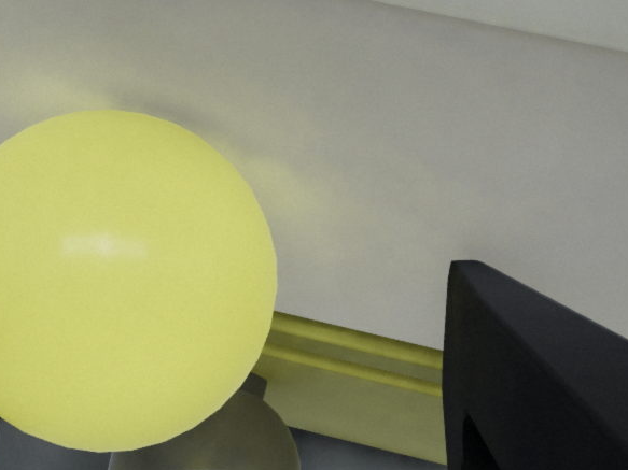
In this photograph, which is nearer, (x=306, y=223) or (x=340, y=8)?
(x=340, y=8)

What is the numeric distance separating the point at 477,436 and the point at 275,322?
0.145ft

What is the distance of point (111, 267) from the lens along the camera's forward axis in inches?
2.45

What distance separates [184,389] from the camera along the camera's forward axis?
6.7 centimetres

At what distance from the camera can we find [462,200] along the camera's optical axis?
0.241 ft

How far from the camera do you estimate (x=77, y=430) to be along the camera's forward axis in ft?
0.220

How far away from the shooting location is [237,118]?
0.071m

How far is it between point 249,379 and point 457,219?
6.4 centimetres

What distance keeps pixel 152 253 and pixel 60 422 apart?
0.047ft

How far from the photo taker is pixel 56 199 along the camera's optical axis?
2.49 inches

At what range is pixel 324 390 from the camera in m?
0.133

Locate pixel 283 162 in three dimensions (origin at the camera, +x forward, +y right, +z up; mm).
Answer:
(75, -2, 6)

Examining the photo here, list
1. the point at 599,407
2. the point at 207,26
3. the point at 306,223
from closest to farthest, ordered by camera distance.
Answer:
the point at 599,407
the point at 207,26
the point at 306,223

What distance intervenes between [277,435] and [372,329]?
2.9 cm

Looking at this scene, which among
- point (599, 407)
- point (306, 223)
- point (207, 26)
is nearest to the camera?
point (599, 407)

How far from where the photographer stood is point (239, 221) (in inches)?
2.70

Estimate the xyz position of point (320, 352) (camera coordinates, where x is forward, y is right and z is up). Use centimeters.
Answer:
(11.7, 0.1, -1.5)

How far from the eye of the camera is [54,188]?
0.209 ft

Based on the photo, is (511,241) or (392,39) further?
(511,241)

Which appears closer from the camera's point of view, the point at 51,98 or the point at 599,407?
the point at 599,407

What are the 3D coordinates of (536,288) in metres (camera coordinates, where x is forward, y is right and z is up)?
(0.085, 0.021, -0.005)

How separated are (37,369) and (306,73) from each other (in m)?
0.027
